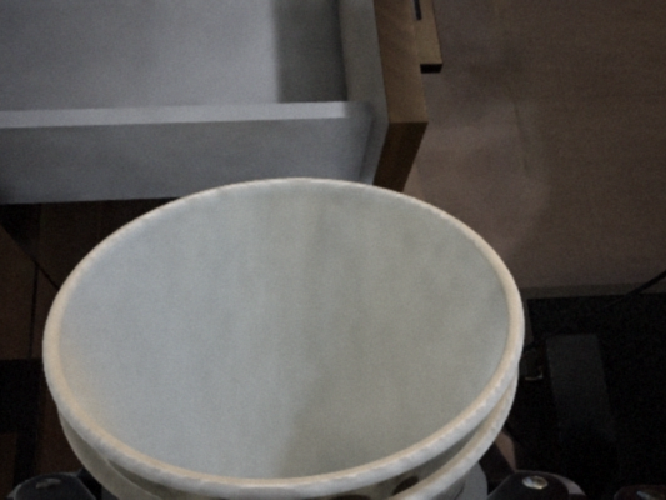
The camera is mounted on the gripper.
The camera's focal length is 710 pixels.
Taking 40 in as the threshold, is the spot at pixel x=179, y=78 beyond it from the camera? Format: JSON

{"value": false}

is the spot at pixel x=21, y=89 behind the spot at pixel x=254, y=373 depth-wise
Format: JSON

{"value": true}

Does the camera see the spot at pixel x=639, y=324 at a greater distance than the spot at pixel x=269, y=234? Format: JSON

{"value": true}

